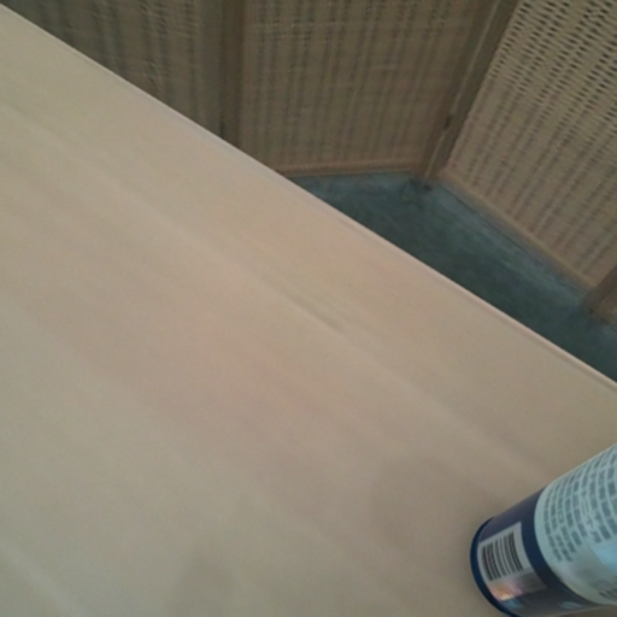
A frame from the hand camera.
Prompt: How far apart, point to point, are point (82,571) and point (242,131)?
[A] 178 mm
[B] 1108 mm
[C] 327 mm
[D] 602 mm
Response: B

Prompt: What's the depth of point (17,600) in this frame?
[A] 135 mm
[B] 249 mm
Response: B

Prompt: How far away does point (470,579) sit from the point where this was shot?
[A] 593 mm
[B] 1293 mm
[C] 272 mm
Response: C

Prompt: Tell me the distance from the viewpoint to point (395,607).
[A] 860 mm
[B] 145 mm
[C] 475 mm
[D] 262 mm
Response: D

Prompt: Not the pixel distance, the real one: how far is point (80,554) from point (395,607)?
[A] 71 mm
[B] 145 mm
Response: B

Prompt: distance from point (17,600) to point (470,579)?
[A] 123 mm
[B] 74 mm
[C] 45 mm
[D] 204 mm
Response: D

